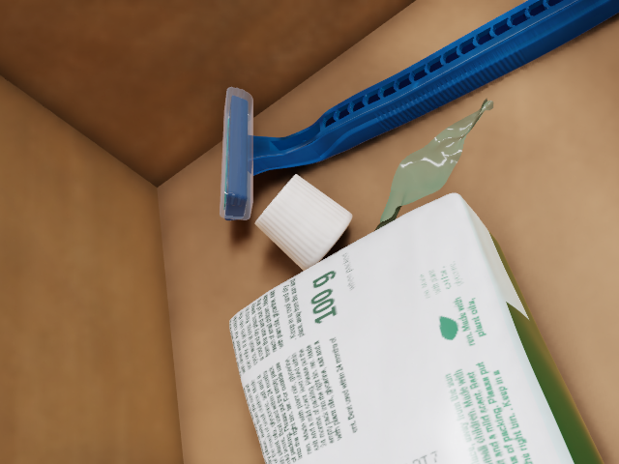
I want to know how far the toothpaste cap seen at (301, 234) is from the camera. Answer in a sentence. Answer: It's roughly 15.6 centimeters from the lens.
How far off is the blue razor seen at (488, 53) from whoever took this picture? Tell me briefly. Answer: Approximately 16.0 centimeters.
Of the spot at (156, 402) and the spot at (162, 176), is the latter farther from the camera? Write 1 for yes and 0 for no. Answer: 1
What is the depth value of the spot at (484, 58)? Answer in a sentence. Answer: The spot at (484, 58) sits about 16.1 centimeters away.
Distance of the blue razor seen at (488, 53) relative to the toothpaste cap seen at (301, 234)? Tell me briefly. Answer: About 6.2 centimeters.
Tell me how much more distant the spot at (553, 112) is than the spot at (316, 373). Tell me briefly. Answer: 3.1 centimeters farther.
does the spot at (496, 19) sit closer to the lens than the spot at (439, 294) does
Write 1 for yes and 0 for no. Answer: 0
